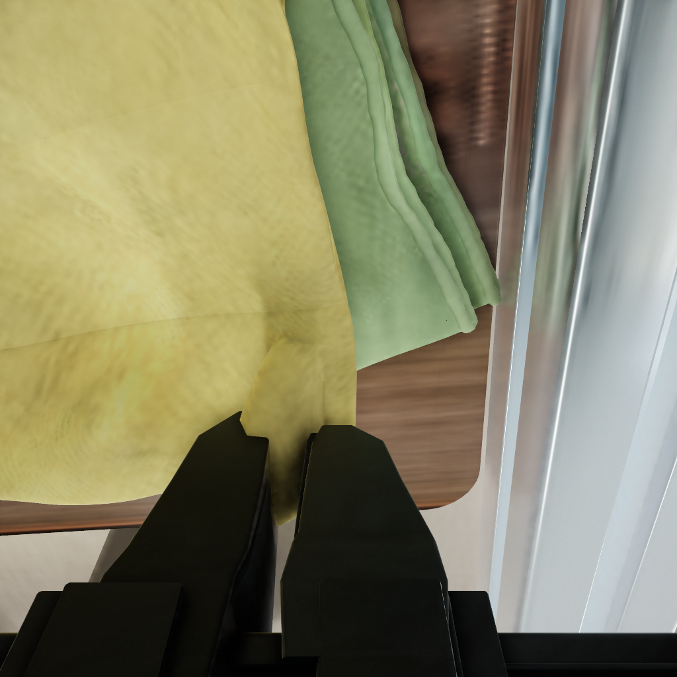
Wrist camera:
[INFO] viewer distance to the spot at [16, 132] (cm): 8.0
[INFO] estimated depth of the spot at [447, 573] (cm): 39.7
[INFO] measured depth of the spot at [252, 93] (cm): 6.9
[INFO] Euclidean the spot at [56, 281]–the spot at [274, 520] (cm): 6.0
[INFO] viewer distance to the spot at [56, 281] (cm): 10.1
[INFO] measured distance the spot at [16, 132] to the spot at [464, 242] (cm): 8.0
